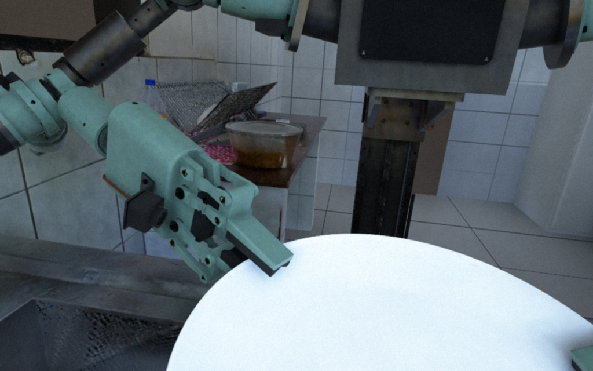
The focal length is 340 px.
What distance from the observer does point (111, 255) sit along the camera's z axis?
0.50m

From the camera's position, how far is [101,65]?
0.60 meters

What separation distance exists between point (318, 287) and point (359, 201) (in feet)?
2.12

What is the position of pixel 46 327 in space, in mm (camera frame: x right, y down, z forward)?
(-318, 181, 436)

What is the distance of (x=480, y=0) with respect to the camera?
502mm

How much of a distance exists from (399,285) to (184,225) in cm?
18.6

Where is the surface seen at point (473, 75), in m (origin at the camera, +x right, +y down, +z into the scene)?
(0.279, -0.172, 0.538)

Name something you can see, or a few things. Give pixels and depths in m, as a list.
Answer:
- tub [254,153]: 1.153 m
- dark wire rack [248,103]: 1.625 m

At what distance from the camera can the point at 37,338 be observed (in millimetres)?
433

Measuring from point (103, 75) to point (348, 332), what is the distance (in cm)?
62.2

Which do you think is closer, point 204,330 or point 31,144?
point 204,330

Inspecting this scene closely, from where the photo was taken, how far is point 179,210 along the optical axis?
295 millimetres

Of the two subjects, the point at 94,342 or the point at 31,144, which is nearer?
the point at 94,342

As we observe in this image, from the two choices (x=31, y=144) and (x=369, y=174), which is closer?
(x=31, y=144)

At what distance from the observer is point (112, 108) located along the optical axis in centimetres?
35.8

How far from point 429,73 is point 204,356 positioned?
0.52m

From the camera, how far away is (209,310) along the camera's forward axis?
0.723 feet

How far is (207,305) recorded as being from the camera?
222 millimetres
